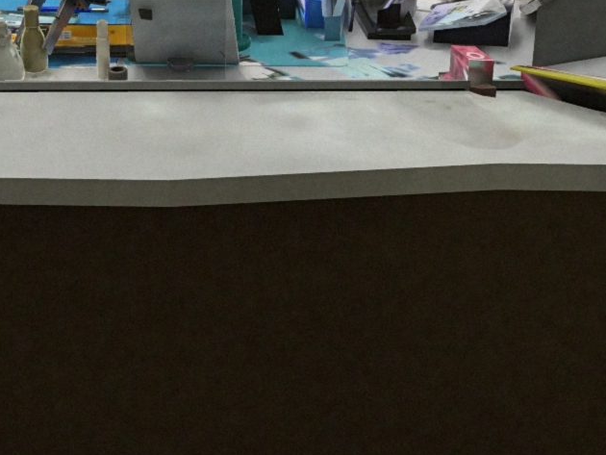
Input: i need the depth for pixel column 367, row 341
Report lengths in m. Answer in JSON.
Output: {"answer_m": 1.86}
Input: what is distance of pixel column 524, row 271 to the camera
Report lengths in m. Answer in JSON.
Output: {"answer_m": 1.82}
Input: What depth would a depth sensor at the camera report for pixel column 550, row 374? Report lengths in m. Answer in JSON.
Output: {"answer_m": 1.89}
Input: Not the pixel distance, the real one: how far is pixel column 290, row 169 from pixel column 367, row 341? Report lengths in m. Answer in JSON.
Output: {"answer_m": 0.28}
